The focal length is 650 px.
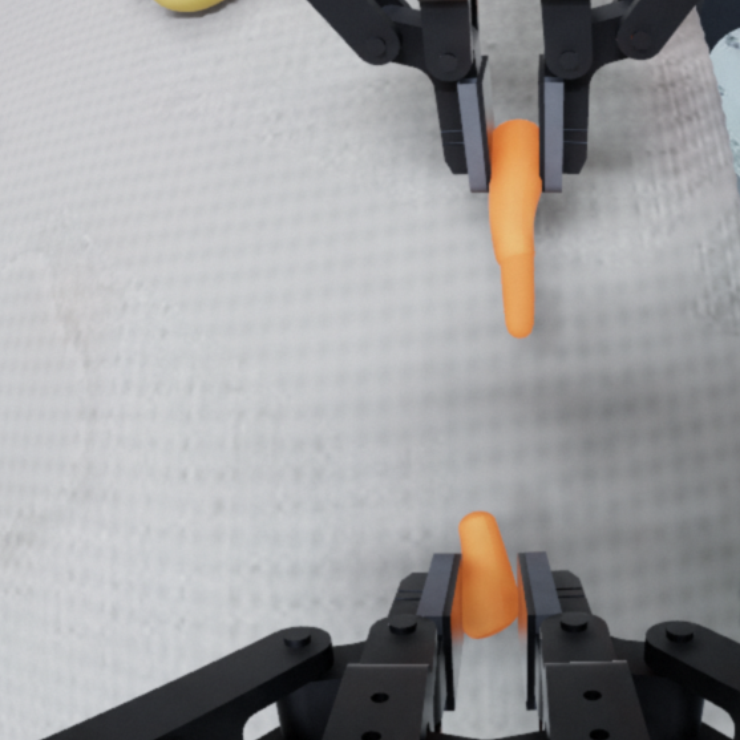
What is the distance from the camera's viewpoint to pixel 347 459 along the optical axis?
22.6 centimetres

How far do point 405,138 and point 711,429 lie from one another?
165 mm

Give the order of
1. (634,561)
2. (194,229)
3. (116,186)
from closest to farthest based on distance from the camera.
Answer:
1. (634,561)
2. (194,229)
3. (116,186)

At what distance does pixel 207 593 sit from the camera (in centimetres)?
22.5

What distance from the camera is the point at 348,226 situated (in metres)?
0.252

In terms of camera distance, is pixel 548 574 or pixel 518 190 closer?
pixel 548 574

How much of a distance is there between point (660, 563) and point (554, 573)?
0.075 meters

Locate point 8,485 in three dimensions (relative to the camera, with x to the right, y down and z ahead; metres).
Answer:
(-0.165, 0.048, 0.261)

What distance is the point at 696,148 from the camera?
8.98 inches

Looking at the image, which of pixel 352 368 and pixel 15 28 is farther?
pixel 15 28

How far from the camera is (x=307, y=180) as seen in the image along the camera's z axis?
26.3cm

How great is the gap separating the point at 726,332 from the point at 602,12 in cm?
12.2

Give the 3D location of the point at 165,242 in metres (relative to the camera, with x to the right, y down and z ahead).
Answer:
(-0.090, -0.056, 0.272)

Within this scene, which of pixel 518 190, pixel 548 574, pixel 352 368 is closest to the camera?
pixel 548 574

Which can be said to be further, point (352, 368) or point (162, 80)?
point (162, 80)

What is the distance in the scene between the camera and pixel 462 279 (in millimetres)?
234

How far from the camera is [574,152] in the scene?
0.562 ft

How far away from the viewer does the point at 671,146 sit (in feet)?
0.757

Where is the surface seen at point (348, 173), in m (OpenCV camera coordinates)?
(-0.010, -0.080, 0.259)

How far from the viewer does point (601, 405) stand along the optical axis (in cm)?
21.0

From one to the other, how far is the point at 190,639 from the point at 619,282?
205mm

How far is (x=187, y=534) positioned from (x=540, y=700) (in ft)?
0.534

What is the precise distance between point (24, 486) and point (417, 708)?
0.796ft
